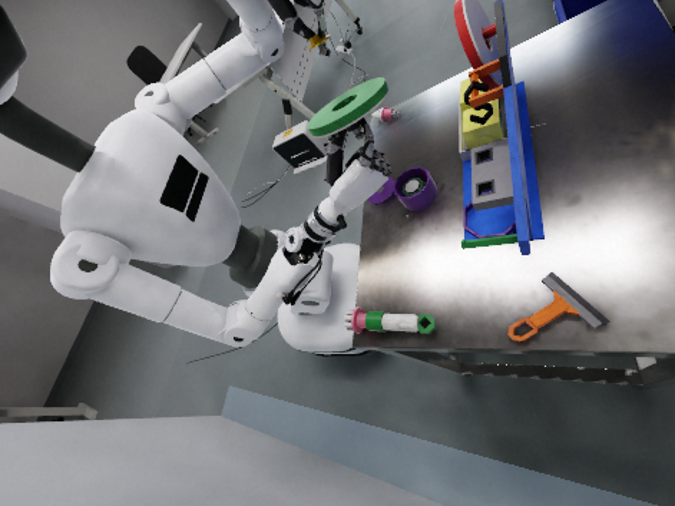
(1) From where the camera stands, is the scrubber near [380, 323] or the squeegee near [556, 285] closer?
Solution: squeegee
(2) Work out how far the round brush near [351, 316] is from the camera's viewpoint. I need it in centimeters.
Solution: 49.1
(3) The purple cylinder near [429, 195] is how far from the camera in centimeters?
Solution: 52.1
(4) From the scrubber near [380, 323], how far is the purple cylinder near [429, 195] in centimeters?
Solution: 25.3
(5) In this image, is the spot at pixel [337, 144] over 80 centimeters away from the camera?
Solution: No.
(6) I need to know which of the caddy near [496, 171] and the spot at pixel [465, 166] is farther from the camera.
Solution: spot at pixel [465, 166]
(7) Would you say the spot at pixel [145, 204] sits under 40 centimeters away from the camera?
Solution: No.
